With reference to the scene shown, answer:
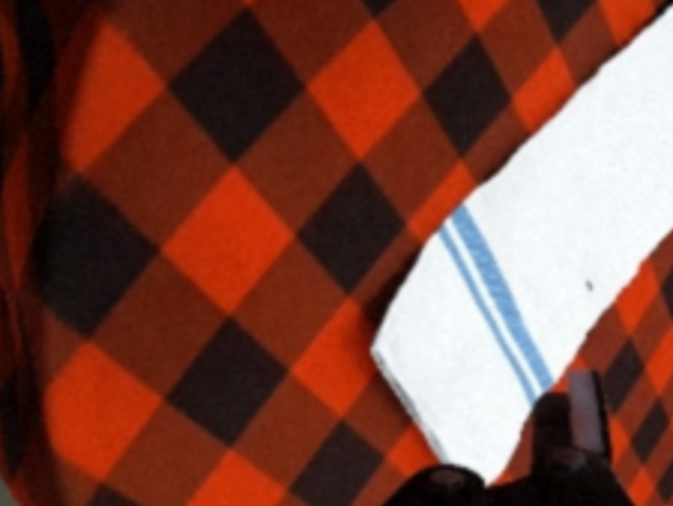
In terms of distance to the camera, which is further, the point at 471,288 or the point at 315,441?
the point at 471,288

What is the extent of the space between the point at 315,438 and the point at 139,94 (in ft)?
0.557

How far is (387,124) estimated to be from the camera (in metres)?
0.325

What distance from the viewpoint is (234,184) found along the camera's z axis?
0.957ft

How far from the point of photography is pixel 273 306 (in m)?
0.316

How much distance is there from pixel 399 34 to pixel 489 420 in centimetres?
20.1

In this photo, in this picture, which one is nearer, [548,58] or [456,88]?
[456,88]

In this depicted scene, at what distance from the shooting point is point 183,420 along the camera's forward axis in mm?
304

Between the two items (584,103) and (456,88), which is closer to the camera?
(456,88)

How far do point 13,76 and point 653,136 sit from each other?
0.354 m

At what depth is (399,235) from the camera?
34.5 centimetres

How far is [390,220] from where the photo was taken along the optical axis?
34.0 cm

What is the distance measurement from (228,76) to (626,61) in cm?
22.8

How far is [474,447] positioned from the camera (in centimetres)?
38.7

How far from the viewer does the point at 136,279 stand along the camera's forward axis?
0.913ft

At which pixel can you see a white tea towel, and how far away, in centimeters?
[489,273], 38.1 centimeters

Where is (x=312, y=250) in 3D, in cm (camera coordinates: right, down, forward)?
(-1.0, -0.1, 32.0)

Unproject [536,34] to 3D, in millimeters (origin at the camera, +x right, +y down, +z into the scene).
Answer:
(94, -106, 362)
